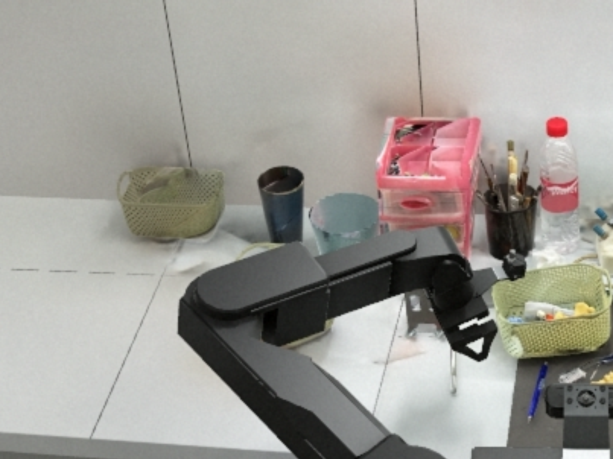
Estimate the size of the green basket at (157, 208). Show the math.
Real size ≈ 17.7 cm
Edges: (118, 200), (225, 204)
Apparent size = sqrt((225 - 118)^2 + (204 - 200)^2) = 107 px
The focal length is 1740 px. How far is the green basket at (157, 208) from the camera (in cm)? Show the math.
Distance from the camera = focal length * real size / apparent size = 1740 * 17.7 / 107 = 287.8 cm
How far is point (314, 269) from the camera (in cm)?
217.2
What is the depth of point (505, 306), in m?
2.615
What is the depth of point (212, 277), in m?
2.147
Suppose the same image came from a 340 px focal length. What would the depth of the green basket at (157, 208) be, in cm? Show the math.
Distance from the camera = focal length * real size / apparent size = 340 * 17.7 / 107 = 56.2 cm
